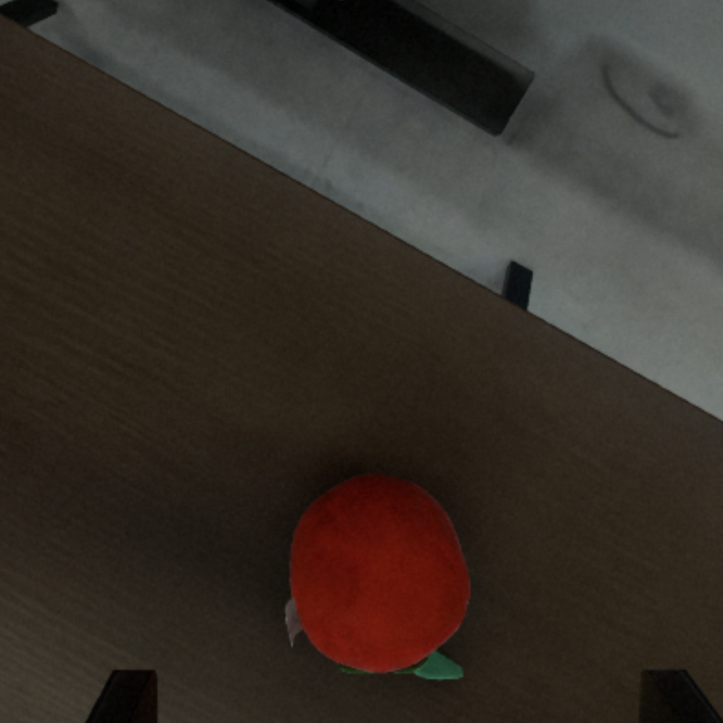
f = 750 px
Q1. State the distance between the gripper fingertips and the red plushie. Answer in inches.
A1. 1.9

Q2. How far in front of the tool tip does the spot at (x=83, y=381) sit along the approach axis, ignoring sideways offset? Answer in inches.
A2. 3.5

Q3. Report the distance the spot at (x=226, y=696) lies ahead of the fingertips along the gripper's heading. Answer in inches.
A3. 3.5

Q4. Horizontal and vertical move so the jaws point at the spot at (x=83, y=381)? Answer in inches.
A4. 3.6 to the left / 1.6 up

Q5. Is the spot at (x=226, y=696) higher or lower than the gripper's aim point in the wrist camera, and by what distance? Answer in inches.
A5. 2.5 down

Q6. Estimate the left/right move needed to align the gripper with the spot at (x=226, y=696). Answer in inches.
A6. 1.9 to the left

